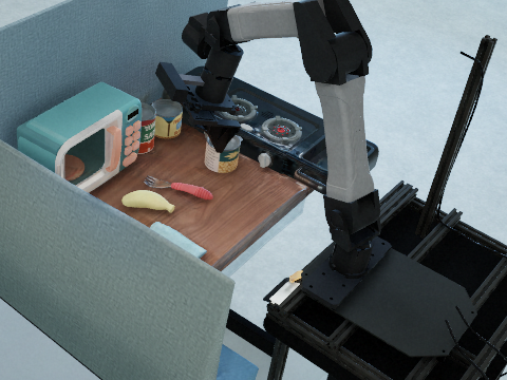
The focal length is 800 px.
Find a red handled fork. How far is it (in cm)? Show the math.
Pixel: (176, 186)
Edges: (144, 180), (212, 195)
Size in pixels = sqrt((212 - 144)**2 + (195 - 180)**2) = 70 px
Real size ~ 13.3 cm
Distance from the camera = focal length * real size / size in pixels = 800 * 13.3 / 70 = 152.0 cm
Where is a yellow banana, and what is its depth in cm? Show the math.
Pixel: (139, 198)
Edges: (123, 196), (168, 203)
Size in pixels = sqrt((168 - 123)**2 + (203 - 196)**2) = 46 px
Real size ~ 8.2 cm
Distance from the camera = focal length * real size / size in pixels = 800 * 8.2 / 46 = 142.6 cm
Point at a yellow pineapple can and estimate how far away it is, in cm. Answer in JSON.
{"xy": [168, 129], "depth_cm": 162.4}
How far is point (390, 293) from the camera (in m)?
1.350
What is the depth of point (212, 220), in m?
1.464
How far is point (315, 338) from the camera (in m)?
1.305
